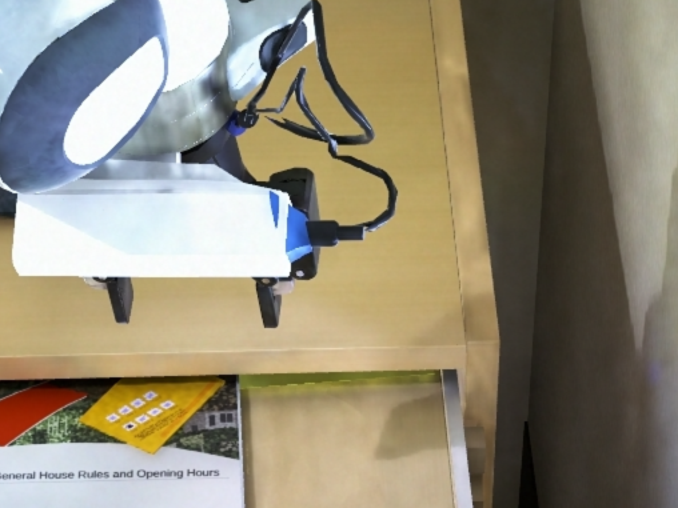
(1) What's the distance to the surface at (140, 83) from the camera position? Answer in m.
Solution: 1.8 m
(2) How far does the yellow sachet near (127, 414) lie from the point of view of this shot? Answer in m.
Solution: 2.3 m
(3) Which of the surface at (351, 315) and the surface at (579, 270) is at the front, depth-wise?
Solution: the surface at (351, 315)
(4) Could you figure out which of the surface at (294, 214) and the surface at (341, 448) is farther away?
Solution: the surface at (341, 448)
